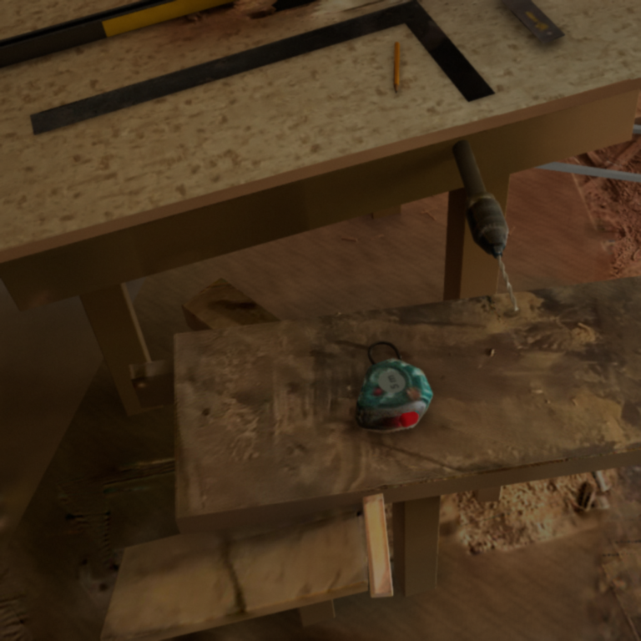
Compared with the teal tape measure at (x=393, y=392), is point (x=83, y=234) farther from the camera? Reply YES or NO.
Answer:
YES
point (x=132, y=569) vs point (x=608, y=137), which is further away
Answer:
Point (x=608, y=137)
quick check: point (x=554, y=560) or point (x=236, y=466) closer to cam?
Answer:
Point (x=236, y=466)
